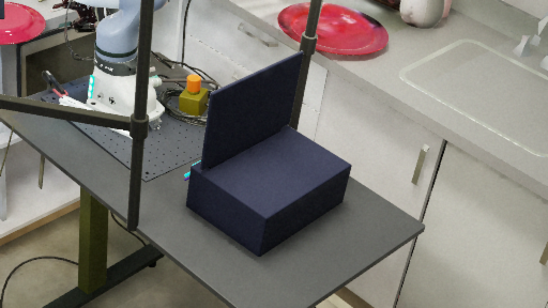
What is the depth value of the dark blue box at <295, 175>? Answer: About 7.4 feet.
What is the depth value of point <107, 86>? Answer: About 8.1 feet.
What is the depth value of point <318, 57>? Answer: About 9.4 feet.
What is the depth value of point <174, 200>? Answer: About 7.5 feet.
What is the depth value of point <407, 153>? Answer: About 9.2 feet.
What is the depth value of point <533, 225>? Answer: About 8.5 feet.
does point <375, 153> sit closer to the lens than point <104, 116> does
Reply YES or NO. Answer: NO
